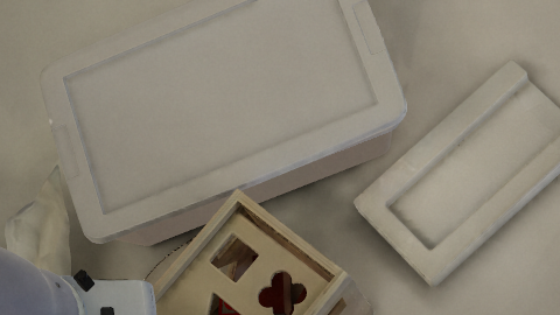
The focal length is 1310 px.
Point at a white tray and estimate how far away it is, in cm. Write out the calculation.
Position in the image: (421, 202)
Opposite edges: (391, 246), (551, 100)
Span in pixels = √((551 - 391)² + (246 - 100)²) = 217 px
Physical span ≈ 22.1 cm
Depth = focal length · physical span / span in pixels = 1310 · 22.1 / 217 = 133.4 cm
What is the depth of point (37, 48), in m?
1.476
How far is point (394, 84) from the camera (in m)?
1.241
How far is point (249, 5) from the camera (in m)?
1.303
